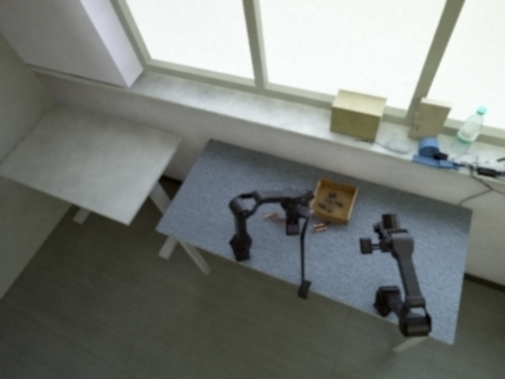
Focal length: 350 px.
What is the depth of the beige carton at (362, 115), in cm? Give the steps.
True span: about 20.2 cm
Endpoints: (331, 108), (381, 120)
Span in pixels = sqrt((381 - 331)^2 + (120 - 108)^2) = 51 px
Distance = focal length * true span / span in pixels = 350 * 20.2 / 51 = 138.6 cm
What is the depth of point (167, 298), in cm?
229.1
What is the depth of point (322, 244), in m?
1.56
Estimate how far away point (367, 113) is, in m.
1.38
